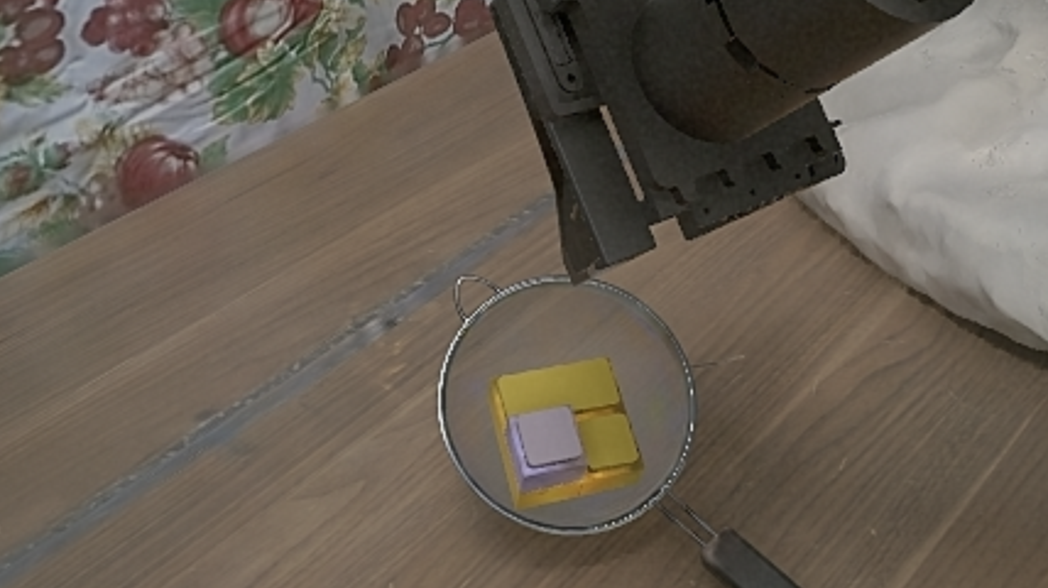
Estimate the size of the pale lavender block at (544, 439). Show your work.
True size ≈ 3.5 cm
Edges: (538, 411), (554, 484)
Apparent size = √((554 − 538)² + (484 − 411)²) = 75 px
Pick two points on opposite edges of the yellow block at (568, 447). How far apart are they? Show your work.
True size ≈ 6.5 cm
Edges: (551, 367), (579, 497)
Apparent size = √((579 − 551)² + (497 − 367)²) = 133 px
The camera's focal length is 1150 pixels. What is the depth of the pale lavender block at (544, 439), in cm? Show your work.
Depth = focal length × true size / apparent size = 1150 × 3.5 / 75 = 53.7 cm
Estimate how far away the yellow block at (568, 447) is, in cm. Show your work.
Depth = focal length × true size / apparent size = 1150 × 6.5 / 133 = 56.2 cm
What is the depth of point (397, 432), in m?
0.646
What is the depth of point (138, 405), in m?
0.680
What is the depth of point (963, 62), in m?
0.782
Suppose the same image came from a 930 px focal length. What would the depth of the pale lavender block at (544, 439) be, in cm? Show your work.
Depth = focal length × true size / apparent size = 930 × 3.5 / 75 = 43.4 cm
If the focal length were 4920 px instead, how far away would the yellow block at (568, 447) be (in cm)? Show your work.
Depth = focal length × true size / apparent size = 4920 × 6.5 / 133 = 240.5 cm
